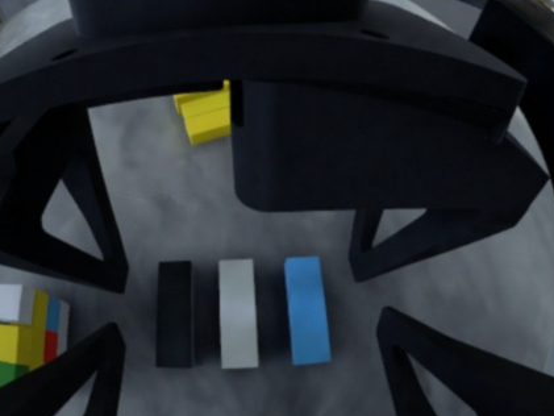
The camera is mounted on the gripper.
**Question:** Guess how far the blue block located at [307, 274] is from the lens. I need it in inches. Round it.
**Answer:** Around 6 in.

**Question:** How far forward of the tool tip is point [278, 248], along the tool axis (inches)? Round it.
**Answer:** Around 2 in.

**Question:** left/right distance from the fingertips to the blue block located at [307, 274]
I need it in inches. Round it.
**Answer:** Right: 1 in.

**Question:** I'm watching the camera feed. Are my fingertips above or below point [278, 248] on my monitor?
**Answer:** Below.

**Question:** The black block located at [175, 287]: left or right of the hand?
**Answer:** Left.

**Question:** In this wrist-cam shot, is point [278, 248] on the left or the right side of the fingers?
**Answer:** Right.

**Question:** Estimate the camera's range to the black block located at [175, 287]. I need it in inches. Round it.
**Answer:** Around 5 in.

